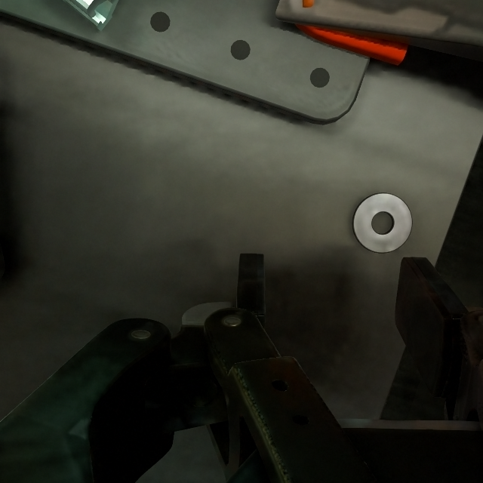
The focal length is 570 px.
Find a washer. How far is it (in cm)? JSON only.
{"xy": [393, 244], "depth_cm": 18.8}
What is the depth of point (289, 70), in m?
0.173
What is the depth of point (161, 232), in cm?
19.0
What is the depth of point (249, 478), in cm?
8.3
